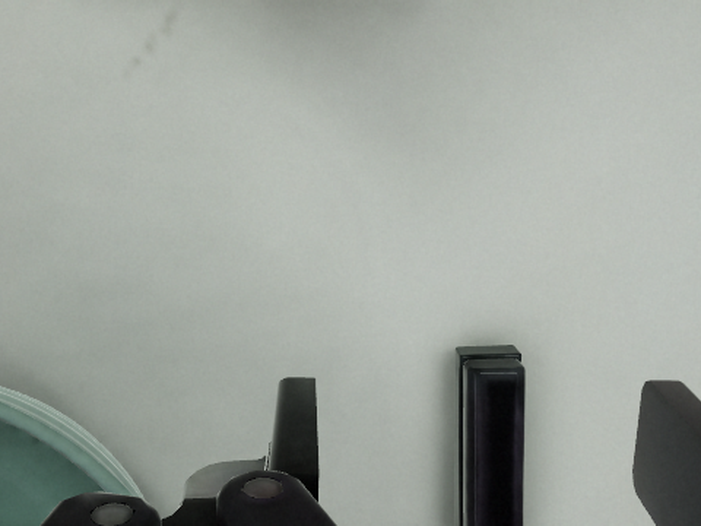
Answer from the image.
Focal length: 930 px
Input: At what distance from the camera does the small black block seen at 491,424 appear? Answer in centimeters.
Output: 29.0 centimeters
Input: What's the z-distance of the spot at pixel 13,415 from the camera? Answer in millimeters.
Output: 211 millimeters
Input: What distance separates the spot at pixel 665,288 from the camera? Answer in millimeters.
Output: 308 millimeters
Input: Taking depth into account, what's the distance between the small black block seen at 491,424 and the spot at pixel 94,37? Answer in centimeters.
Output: 17.0 centimeters
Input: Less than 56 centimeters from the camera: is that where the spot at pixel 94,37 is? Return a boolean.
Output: True
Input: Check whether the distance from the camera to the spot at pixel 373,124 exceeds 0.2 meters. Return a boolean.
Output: True
